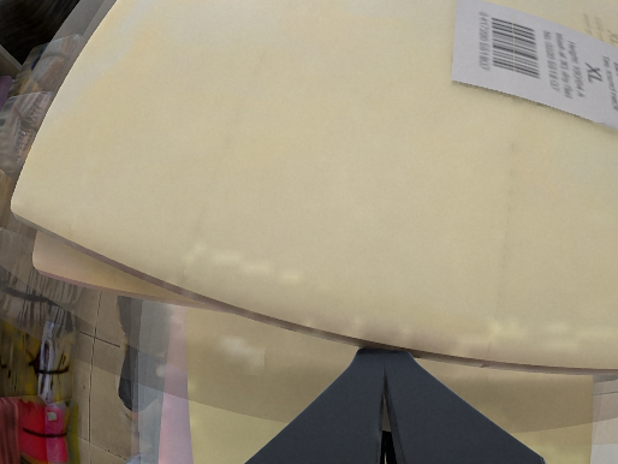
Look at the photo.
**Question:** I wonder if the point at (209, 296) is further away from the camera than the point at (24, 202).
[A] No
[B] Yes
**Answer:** [A]

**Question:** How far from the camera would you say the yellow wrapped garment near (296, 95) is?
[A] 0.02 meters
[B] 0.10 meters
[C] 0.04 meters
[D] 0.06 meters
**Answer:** [B]

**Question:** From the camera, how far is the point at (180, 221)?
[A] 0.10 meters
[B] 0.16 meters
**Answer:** [A]

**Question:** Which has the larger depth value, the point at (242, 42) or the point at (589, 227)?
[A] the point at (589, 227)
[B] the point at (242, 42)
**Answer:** [B]

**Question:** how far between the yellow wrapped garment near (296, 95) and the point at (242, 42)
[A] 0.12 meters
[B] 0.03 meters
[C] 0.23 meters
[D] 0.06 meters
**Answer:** [B]

